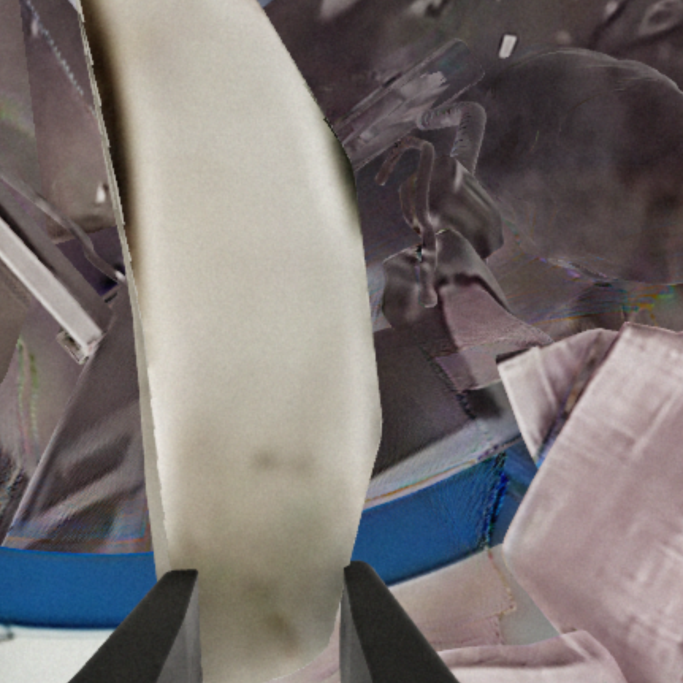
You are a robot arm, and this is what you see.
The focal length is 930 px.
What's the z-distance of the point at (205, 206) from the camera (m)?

The point at (205, 206) sits about 0.086 m away.

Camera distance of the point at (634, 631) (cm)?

23.2 cm.

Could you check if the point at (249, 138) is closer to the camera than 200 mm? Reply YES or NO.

YES.

